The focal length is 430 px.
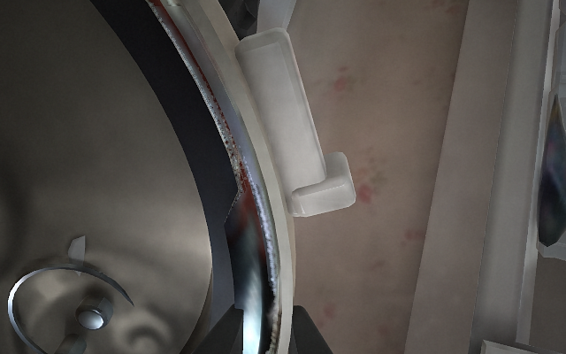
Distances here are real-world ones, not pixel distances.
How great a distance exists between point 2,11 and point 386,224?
0.505 metres

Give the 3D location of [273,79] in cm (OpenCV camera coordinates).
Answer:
(-0.2, -1.9, 8.4)

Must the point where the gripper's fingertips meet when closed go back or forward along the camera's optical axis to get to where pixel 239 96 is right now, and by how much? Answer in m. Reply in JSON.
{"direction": "back", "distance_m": 0.031}

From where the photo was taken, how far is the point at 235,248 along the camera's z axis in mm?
97

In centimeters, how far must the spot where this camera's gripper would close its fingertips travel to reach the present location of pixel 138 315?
6.3

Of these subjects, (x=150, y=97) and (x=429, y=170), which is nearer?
(x=150, y=97)

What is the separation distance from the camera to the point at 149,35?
8.9 cm

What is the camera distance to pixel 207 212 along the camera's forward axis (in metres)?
0.107

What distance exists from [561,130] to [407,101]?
37.0 centimetres

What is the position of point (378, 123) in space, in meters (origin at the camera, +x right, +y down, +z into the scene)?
(0.140, -0.078, 0.630)

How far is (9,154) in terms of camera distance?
0.134 metres

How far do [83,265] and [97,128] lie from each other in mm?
52

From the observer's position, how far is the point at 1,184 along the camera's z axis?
13.9 cm

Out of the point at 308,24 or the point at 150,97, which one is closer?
the point at 150,97

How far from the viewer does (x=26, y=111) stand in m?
0.126

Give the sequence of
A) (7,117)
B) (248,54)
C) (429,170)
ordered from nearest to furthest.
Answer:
(248,54)
(7,117)
(429,170)

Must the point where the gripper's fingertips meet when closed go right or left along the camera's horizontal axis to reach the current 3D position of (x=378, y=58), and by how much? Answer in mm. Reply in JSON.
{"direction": "right", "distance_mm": 154}

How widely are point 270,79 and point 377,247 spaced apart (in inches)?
19.63

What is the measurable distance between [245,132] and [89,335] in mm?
120

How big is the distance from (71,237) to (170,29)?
9.7 cm

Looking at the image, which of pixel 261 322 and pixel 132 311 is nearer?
pixel 261 322

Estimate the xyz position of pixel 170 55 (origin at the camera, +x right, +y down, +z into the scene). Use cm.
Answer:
(-2.4, -2.5, 9.0)

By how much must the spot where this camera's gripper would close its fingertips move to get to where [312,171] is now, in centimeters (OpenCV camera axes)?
(1.0, -4.0, -2.1)

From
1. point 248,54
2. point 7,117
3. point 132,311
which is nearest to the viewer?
point 248,54

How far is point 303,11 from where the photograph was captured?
2.646 feet

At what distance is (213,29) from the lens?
7.7 cm

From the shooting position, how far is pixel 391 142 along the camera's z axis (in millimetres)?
608
